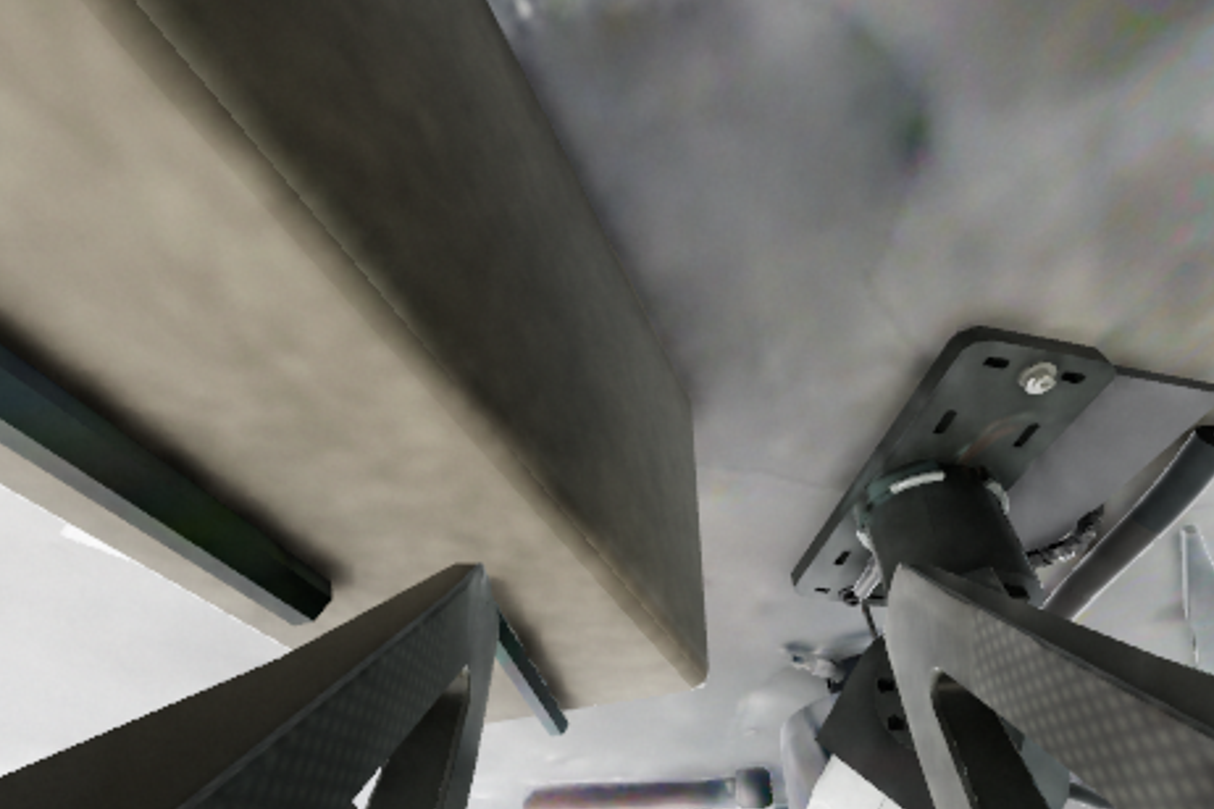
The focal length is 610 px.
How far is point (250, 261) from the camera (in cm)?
9.0
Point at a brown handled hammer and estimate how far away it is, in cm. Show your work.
Location: (752, 799)
Opposite edges: (523, 797), (771, 797)
Size in pixels = 771 - 523 = 248 px
Physical size ~ 26.4 cm
Depth = focal length * physical size / size in pixels = 610 * 26.4 / 248 = 64.9 cm
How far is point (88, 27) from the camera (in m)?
0.070
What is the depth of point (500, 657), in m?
0.162
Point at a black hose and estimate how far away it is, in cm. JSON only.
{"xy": [1144, 529], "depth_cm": 32.3}
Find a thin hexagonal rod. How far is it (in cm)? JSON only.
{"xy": [534, 697], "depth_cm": 17.9}
